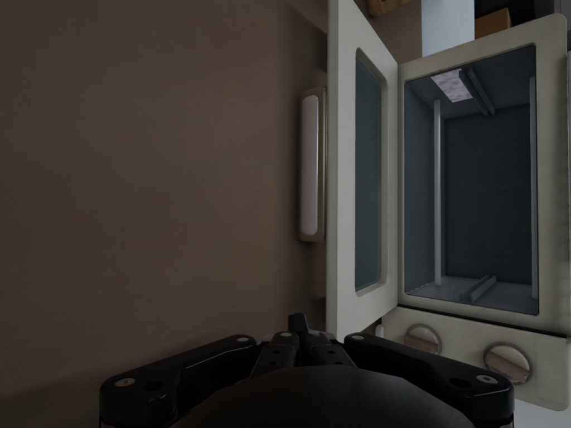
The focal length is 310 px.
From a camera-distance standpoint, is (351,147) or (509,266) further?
(509,266)

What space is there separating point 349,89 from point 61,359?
27.1 cm

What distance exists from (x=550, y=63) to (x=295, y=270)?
31.6 cm

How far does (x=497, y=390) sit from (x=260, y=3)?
28.4 centimetres

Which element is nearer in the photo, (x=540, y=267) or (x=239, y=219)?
(x=239, y=219)

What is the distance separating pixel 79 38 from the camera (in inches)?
6.06

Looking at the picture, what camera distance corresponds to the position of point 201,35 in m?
0.206

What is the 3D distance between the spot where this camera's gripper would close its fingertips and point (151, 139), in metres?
0.141

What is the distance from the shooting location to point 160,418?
0.282 feet

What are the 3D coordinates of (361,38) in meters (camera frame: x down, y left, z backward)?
(-0.167, -0.072, -0.293)

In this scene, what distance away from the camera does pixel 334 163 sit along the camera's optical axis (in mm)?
252

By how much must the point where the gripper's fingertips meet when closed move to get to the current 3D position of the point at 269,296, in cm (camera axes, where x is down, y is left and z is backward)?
(-0.1, 2.0, -7.3)

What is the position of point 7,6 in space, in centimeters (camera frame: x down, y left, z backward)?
(-9.0, 12.1, -13.4)

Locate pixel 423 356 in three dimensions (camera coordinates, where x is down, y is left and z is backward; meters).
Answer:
(0.051, -0.049, -0.109)

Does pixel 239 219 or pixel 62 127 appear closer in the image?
pixel 62 127

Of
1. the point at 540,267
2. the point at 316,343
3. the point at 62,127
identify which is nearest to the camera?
the point at 316,343

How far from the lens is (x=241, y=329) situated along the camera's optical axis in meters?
0.230

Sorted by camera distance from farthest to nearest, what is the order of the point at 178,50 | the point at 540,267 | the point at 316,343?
the point at 540,267 > the point at 178,50 > the point at 316,343

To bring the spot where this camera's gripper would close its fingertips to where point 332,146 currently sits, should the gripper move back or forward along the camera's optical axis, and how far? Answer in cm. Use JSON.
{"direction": "forward", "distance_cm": 7.4}

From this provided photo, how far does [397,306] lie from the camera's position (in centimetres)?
38.3

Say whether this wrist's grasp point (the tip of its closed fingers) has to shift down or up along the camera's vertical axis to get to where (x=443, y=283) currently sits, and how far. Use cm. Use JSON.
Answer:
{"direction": "down", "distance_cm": 3.4}

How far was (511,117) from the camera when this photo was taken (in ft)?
1.546

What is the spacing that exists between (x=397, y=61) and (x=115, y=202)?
17.82 inches

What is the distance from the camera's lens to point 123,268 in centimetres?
16.8

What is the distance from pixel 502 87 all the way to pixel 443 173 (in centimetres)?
15.4

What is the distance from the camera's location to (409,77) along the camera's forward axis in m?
0.388

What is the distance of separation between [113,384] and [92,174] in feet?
0.355
